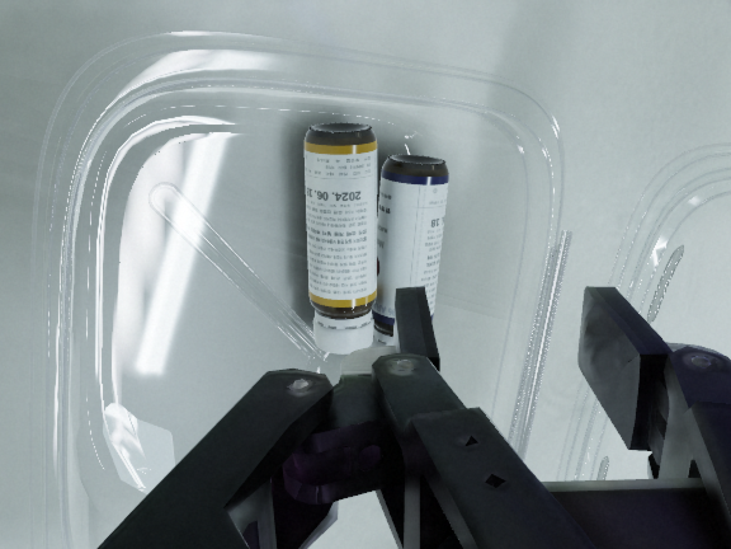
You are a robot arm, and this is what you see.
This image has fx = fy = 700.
1. If you measured straight from the point at 316,413 to the bottle at 333,203 with a ruler, what would you get? I need it in m.
0.121
2. How far from the clear plastic spoon at 249,287 is the point at 607,339? I need it in m.
0.132
3. From this vantage point, how far off is the clear plastic spoon at 249,287? I need it in m.
0.242
4. depth from camera for the point at 607,339
I need it in m.
0.148
5. Is the bottle at 333,203 at less than 0.1 m from the camera? True or false?
False.
6. Estimate the camera's range to the point at 437,385. I need it in m.
0.117
7. Of the point at 343,211 and the point at 512,1, which lies nearer to the camera?
point at 343,211
